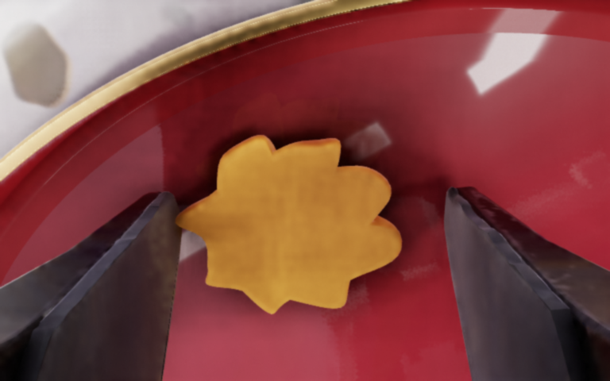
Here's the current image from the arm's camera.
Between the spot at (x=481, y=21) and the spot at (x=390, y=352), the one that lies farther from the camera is the spot at (x=390, y=352).
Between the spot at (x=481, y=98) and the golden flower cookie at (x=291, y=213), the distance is 47 mm.
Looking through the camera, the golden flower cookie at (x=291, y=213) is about 145 mm away.
